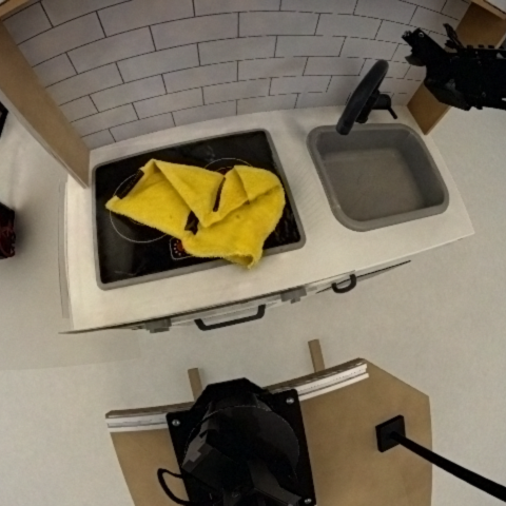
[request] Roughly how long would you say the yellow cloth @ (163, 206) is, in inches?
[reply] 8.0 in
[request] What's the minimum gripper opening that fits around the yellow cloth @ (163, 206), in inches?
[reply] 4.3 in
[request] Camera distance of the yellow cloth @ (163, 206), in inches?
[reply] 13.8 in
